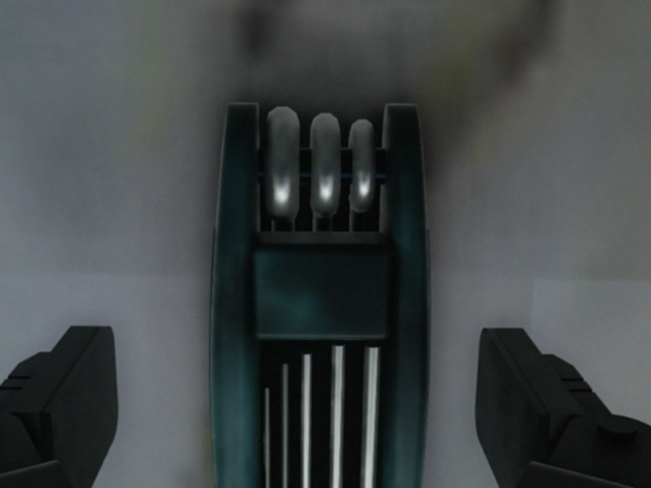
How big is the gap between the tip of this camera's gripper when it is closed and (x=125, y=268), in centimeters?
4.4

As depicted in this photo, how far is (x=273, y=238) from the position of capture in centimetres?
14.8

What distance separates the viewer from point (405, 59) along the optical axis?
16.0 centimetres

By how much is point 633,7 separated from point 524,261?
5.4 centimetres

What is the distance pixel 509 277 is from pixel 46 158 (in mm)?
97

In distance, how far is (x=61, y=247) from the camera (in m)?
0.167

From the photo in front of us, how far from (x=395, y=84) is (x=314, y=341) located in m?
0.053

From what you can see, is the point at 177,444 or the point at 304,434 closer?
the point at 304,434

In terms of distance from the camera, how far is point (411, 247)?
0.144 m

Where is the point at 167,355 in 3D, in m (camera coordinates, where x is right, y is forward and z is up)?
(-0.034, 0.174, -0.024)

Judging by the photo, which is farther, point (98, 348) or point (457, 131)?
point (457, 131)

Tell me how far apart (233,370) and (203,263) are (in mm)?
29

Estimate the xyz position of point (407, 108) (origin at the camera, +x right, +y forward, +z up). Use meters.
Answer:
(0.015, 0.146, 0.024)

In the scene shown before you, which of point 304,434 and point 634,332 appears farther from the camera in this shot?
point 634,332

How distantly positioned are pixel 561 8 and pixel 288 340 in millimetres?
82

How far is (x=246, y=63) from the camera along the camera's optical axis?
0.521ft

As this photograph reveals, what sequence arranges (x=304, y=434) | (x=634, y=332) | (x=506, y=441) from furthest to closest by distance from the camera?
(x=634, y=332) → (x=304, y=434) → (x=506, y=441)

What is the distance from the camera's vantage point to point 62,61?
0.517ft

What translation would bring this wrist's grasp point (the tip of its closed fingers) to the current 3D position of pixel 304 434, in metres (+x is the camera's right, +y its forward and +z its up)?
(0.001, 0.003, -0.011)

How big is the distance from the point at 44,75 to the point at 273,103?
1.76 inches

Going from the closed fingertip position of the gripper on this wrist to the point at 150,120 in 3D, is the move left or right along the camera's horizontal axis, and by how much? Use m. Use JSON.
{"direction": "left", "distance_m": 0.029}

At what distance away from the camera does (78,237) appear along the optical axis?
0.547 feet

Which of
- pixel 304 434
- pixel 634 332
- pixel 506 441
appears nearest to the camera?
pixel 506 441

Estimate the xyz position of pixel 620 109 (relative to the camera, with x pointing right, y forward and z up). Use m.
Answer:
(0.058, 0.164, 0.027)

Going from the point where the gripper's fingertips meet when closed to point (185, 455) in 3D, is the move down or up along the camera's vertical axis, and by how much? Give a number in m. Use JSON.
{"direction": "down", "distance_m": 0.022}

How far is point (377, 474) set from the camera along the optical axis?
163 mm

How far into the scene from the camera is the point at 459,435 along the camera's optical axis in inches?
7.14
